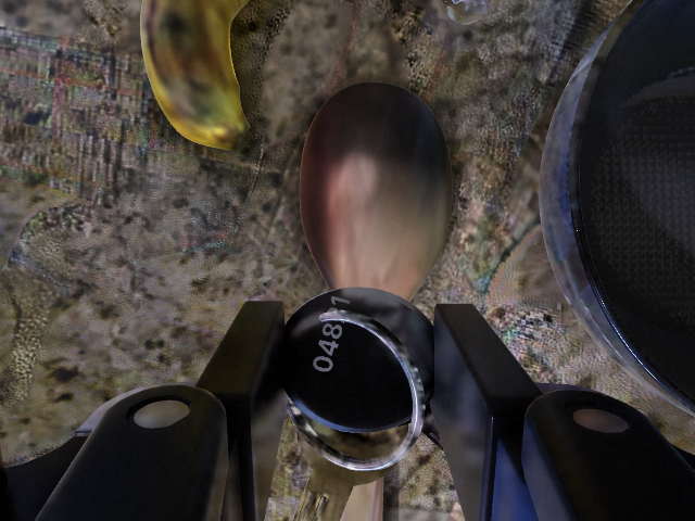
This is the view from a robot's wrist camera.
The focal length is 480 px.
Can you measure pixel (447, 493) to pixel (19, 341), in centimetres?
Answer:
20.2 centimetres
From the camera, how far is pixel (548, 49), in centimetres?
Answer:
22.7 centimetres
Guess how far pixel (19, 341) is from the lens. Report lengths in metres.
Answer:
0.212 metres
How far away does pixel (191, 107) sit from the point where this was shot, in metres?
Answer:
0.195 metres
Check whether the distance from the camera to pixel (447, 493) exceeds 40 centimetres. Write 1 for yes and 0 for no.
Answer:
0
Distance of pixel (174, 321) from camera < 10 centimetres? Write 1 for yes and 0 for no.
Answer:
0
